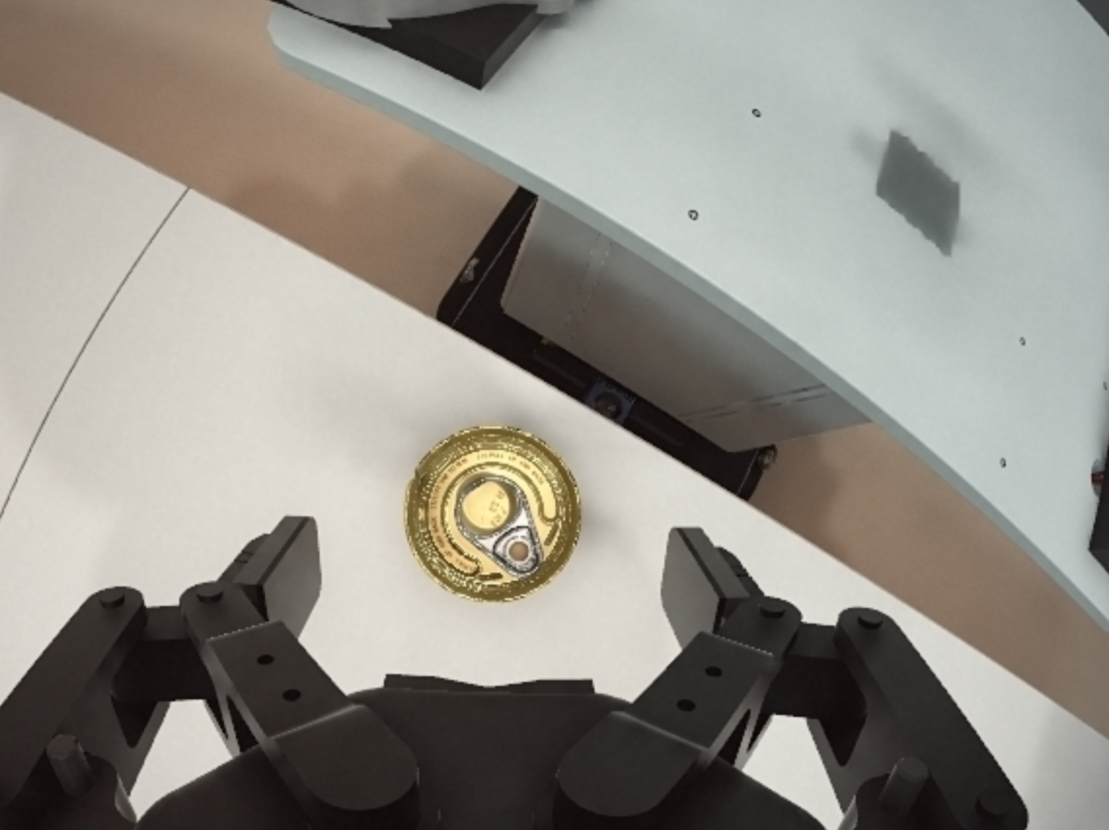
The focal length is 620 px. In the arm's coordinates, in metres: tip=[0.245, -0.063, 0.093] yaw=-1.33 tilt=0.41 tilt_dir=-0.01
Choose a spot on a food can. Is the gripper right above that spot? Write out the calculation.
Food can: at (486, 548)
Where the gripper would land: (481, 543)
Error right in the image ≈ 0.001 m
Error up in the image ≈ -0.001 m
Image right, in the arm's axes = (cos(yaw), sin(yaw)) = (cos(-1.33), sin(-1.33)) = (0.238, -0.971)
Image up, in the arm's axes = (-sin(yaw), cos(yaw)) = (0.971, 0.238)
Move = error right × image right + error up × image up = 0.001 × (0.238, -0.971) + (-0.001) × (0.971, 0.238) = (-0.001, -0.001) m
Target = tip + move = (0.245, -0.063) + (-0.001, -0.001) = (0.244, -0.064) m
Length of the move = √((-0.001)² + (-0.001)²) = 0.001 m
Lined up (within 0.02 m)? 0.001 < 0.02, so yes
